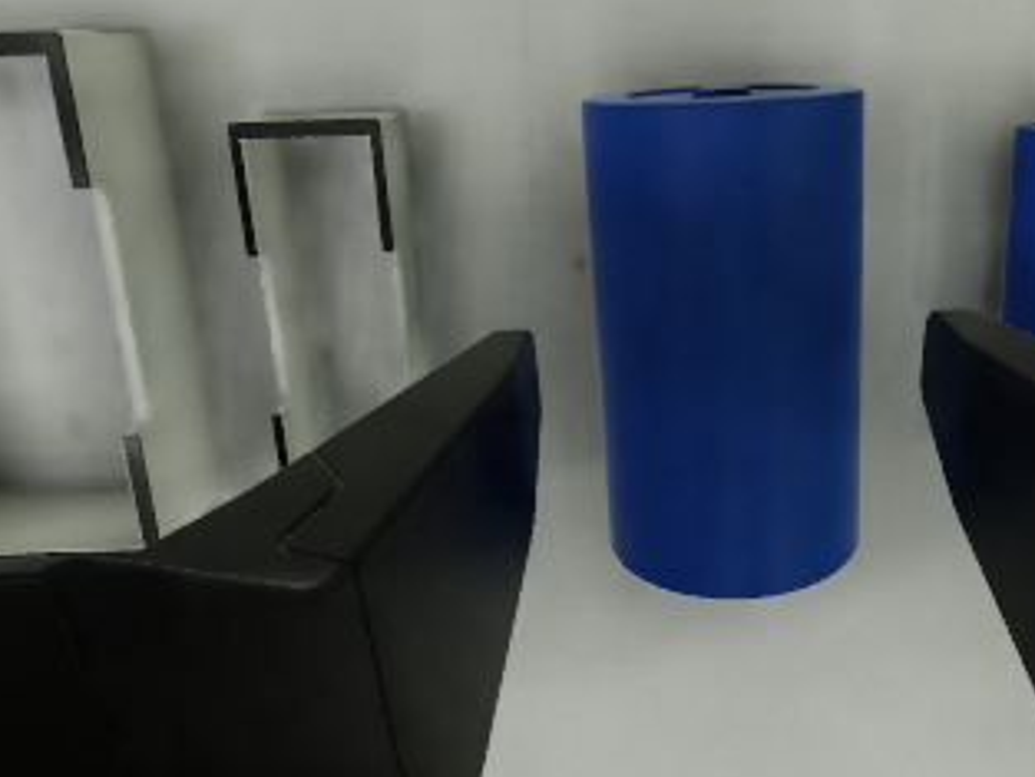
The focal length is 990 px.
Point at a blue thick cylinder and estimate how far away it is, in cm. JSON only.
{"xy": [739, 259], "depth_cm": 10.5}
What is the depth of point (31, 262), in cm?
13.7
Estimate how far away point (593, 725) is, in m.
0.16
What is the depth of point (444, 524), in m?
0.07
